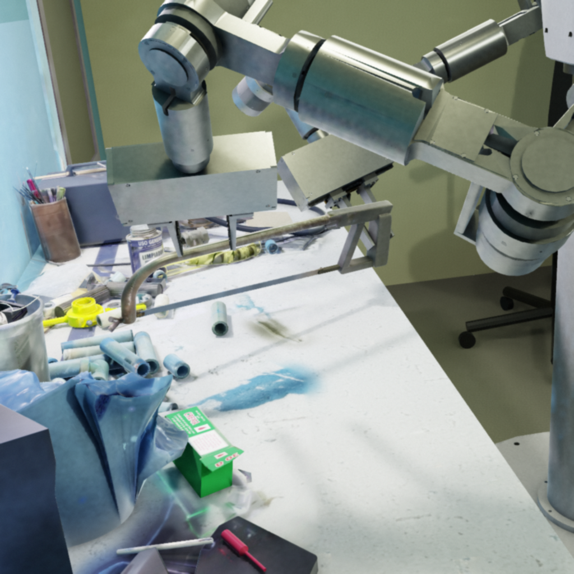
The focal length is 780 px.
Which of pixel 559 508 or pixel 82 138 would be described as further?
pixel 82 138

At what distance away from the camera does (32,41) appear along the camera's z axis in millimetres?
1846

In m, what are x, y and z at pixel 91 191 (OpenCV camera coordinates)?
(-0.395, -0.193, 1.569)

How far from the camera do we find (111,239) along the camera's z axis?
1.607 meters

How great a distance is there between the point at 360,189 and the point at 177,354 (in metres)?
0.388

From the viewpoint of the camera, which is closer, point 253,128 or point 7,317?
point 7,317

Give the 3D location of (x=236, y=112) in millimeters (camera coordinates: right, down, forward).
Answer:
(-192, -666, 2971)

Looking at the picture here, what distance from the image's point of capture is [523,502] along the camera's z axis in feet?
2.394

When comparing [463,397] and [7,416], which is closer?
[7,416]

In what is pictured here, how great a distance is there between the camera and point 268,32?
61.4 cm

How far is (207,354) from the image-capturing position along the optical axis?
3.568 feet

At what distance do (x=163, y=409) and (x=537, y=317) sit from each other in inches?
78.27

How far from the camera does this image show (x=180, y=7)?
2.020ft

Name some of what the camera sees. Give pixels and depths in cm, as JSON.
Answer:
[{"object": "grey hacksaw", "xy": [372, 214], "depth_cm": 114.2}, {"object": "short blue tube", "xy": [171, 364], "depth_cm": 102.4}]

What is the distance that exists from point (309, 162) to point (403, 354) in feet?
1.119

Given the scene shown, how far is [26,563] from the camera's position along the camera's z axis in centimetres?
60.3

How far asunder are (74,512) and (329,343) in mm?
469

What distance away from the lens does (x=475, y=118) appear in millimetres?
583
